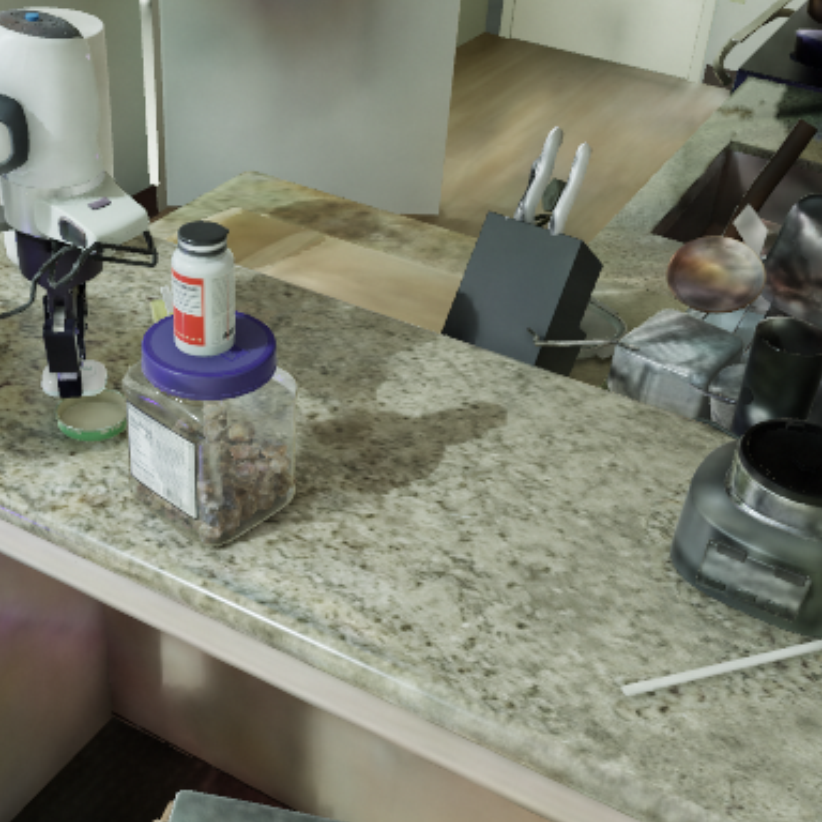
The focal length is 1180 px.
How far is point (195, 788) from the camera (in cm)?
197.4
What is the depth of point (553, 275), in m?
1.397
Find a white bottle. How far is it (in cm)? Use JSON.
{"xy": [212, 330], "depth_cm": 97.4}
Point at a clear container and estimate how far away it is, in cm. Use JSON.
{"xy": [183, 448], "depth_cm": 99.4}
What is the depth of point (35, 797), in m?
1.935
